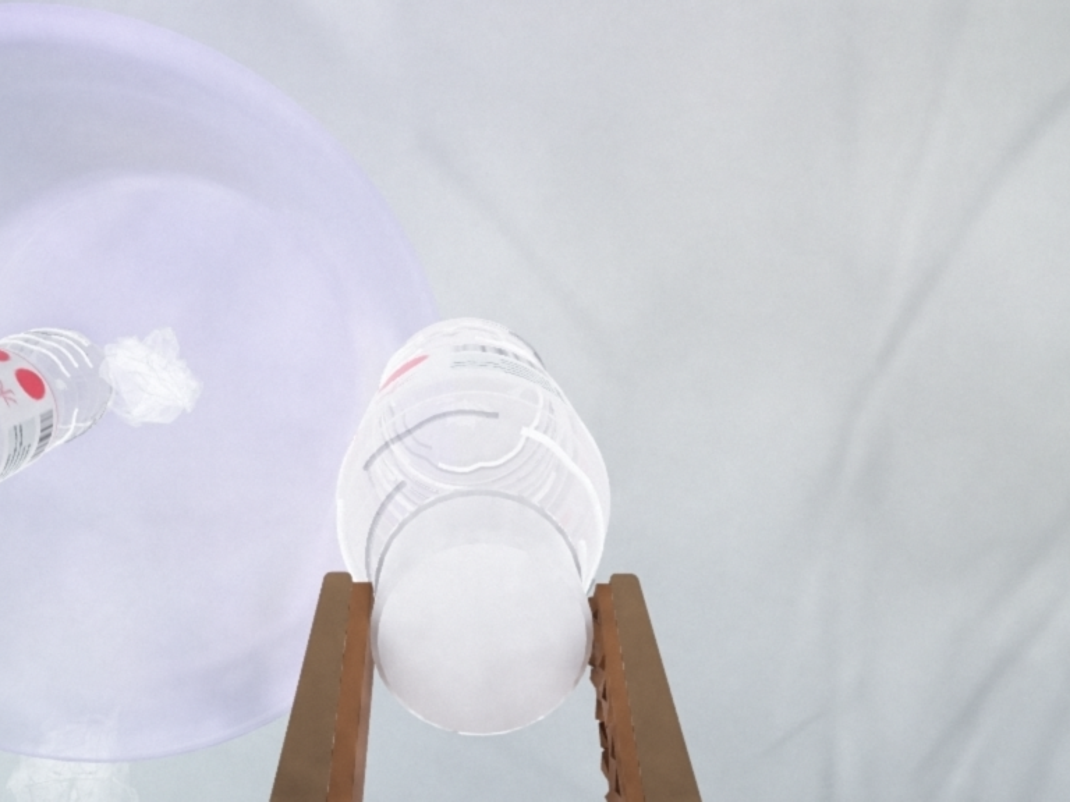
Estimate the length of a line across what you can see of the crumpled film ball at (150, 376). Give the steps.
True size ≈ 4.6 cm
Opposite edges: (142, 341), (161, 423)
Apparent size = √((161 - 142)² + (423 - 341)²) = 84 px
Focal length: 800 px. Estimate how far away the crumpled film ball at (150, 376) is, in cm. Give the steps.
Distance = focal length × true size / apparent size = 800 × 4.6 / 84 = 43.8 cm
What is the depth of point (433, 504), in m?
0.130
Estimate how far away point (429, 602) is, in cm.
11.5
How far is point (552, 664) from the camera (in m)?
0.118
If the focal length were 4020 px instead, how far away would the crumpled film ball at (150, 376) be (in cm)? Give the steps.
Distance = focal length × true size / apparent size = 4020 × 4.6 / 84 = 220.1 cm
